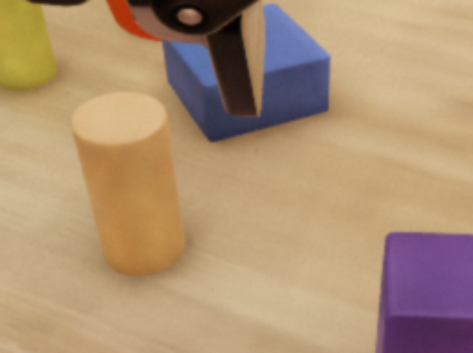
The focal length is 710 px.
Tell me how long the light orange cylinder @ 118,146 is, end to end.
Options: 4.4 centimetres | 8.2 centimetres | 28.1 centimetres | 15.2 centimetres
8.2 centimetres
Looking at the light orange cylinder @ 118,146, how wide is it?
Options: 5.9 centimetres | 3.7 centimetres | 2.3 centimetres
3.7 centimetres
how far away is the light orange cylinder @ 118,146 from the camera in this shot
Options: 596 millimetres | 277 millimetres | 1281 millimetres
277 millimetres
